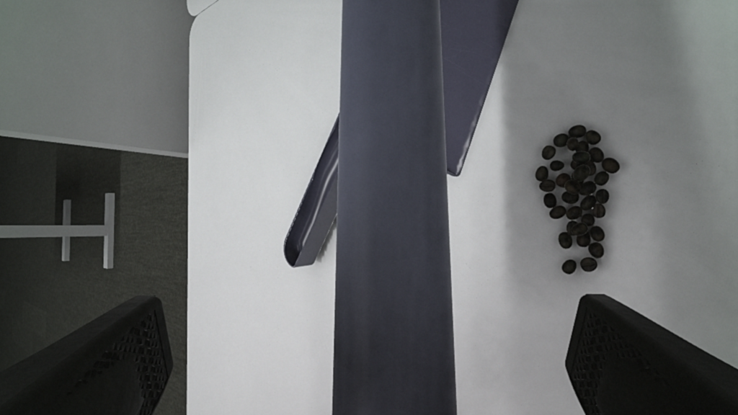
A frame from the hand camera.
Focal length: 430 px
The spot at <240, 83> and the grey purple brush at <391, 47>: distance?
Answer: 45.8cm
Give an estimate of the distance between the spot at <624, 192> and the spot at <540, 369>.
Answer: 12.1cm
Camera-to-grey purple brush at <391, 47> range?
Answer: 9.9cm
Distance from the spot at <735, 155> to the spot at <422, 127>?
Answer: 20.7cm
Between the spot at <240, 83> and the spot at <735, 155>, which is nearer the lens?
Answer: the spot at <735, 155>
